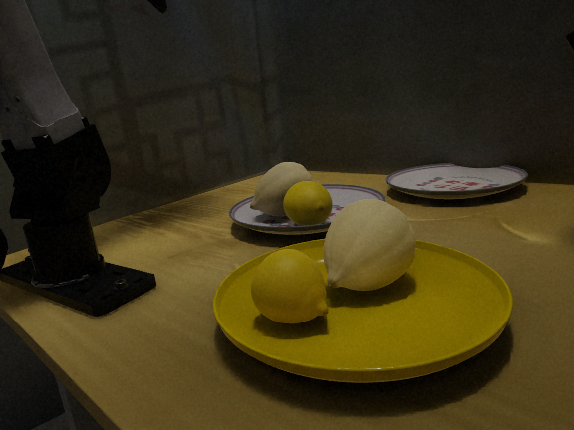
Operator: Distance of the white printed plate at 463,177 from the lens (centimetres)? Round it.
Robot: 67
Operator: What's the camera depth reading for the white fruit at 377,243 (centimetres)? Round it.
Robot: 32
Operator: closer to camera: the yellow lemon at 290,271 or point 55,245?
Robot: yellow lemon at 290,271
